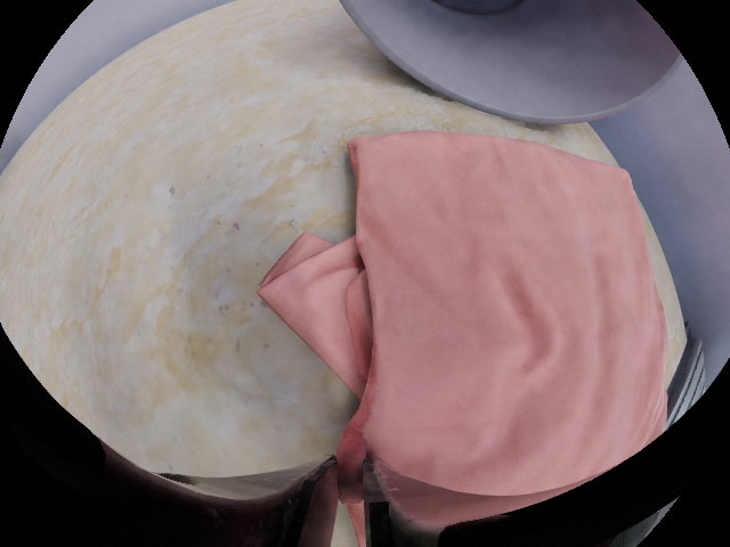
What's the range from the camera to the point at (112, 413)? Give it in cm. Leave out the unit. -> 8.6
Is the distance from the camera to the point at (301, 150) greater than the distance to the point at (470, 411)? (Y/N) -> Y
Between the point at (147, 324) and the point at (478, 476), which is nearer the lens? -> point at (478, 476)
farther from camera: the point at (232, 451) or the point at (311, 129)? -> point at (311, 129)
